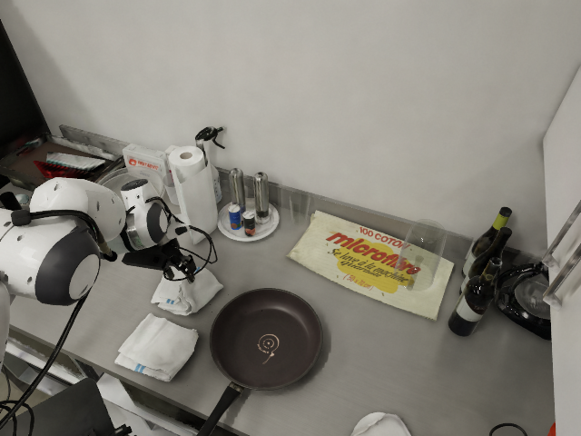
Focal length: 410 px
Need to know if the folded white towel seen at (159, 360) is further from the camera than the paper towel roll seen at (187, 172).
1: Yes
2: No
2
What is the direct line distance between the coffee maker seen at (510, 310) and the dark frying pan seen at (257, 352)?
1: 0.8 m
2: 1.3 m
3: 0.5 m
4: 0.3 m
1
What's the depth of the printed towel seen at (370, 255) in this frame?
1: 2.4 m
2: 1.4 m
2
Determine whether the point at (239, 274) is positioned at a distance of less than 1 m from the camera.
1: Yes
2: No
2
How far does the coffee maker seen at (510, 310) lie from the point of view of this shot?
1: 1.2 m
2: 1.8 m
1
Say the depth of the dark frying pan seen at (257, 352).
1: 1.7 m
2: 3.5 m
3: 1.2 m
4: 2.4 m
3
Compared with the point at (278, 228), is the point at (370, 302) farther from the camera?
1: Yes
2: No
2
From the camera, how far is the point at (38, 29)?
1: 1.5 m
2: 3.0 m
3: 5.9 m
1
